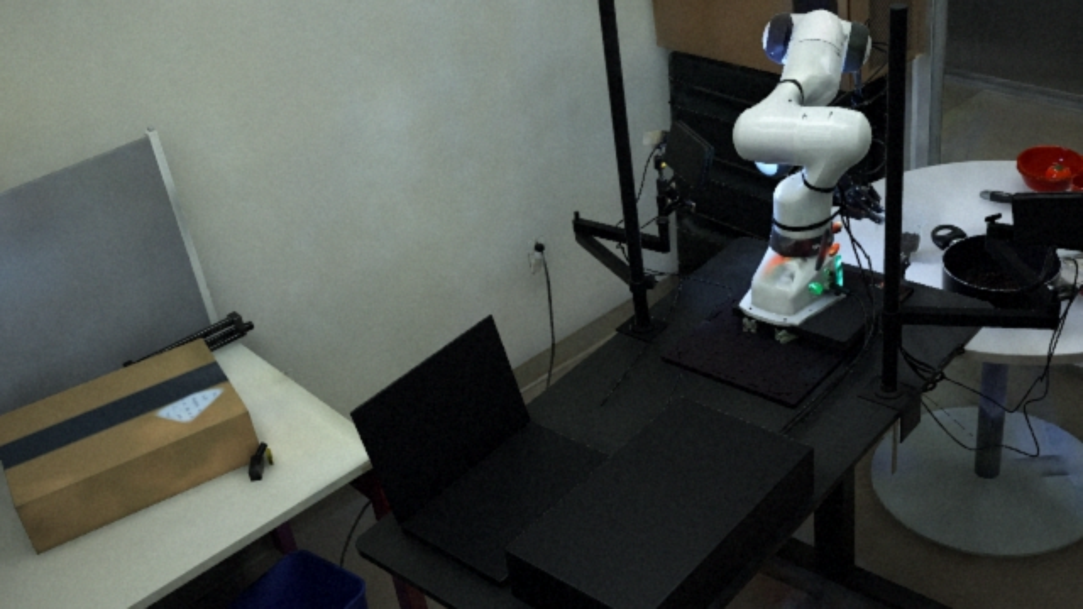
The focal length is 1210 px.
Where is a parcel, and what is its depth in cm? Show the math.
Pixel: (70, 452)
Edge pixels: (10, 489), (236, 391)
Apparent size = sqrt((236 - 10)^2 + (489 - 391)^2) = 246 px
Real size: about 47.3 cm
Depth = focal length * real size / apparent size = 1210 * 47.3 / 246 = 232.7 cm
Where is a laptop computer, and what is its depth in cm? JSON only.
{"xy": [435, 449], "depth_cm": 211.0}
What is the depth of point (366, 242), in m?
3.289
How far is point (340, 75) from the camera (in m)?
3.065
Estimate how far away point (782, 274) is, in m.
2.356
